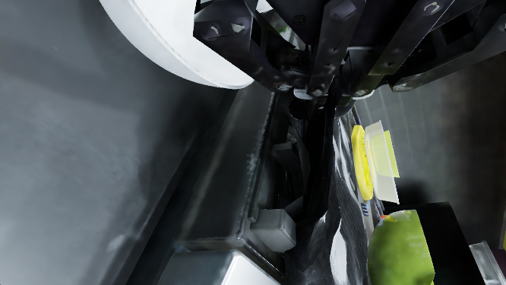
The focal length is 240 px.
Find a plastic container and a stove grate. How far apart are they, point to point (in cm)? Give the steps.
Plastic container: at (375, 158), depth ≈ 46.9 cm
Stove grate: at (274, 163), depth ≈ 19.3 cm
Offset in the image plane ≈ 21.5 cm
Depth offset = 46.9 − 19.3 = 27.6 cm
Straight-line distance = √(offset in the image plane² + depth offset²) = √(21.5² + 27.6²) = 35.0 cm
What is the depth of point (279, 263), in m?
0.17
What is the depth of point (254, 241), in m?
0.15
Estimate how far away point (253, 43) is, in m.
0.10
